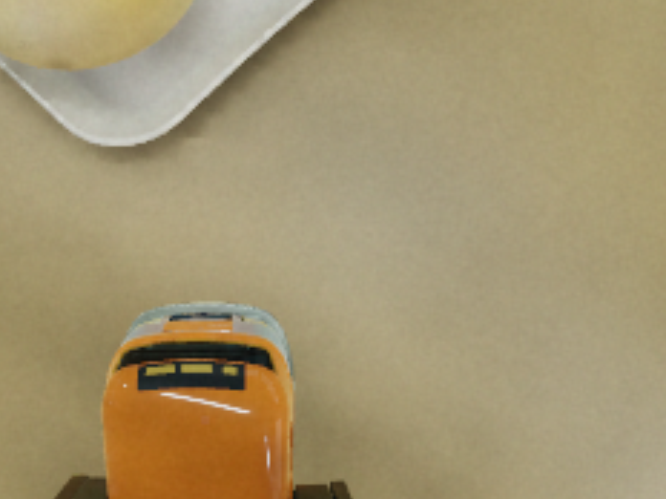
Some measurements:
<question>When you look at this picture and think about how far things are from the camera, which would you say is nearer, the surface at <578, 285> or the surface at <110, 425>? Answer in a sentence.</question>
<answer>The surface at <578, 285> and the surface at <110, 425> differ in depth, and the closer of them is the surface at <110, 425>.</answer>
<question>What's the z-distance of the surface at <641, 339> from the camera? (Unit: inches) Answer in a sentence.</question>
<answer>The surface at <641, 339> has a depth from the camera of 9.8 inches.</answer>
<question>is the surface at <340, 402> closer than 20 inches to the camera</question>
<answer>yes</answer>
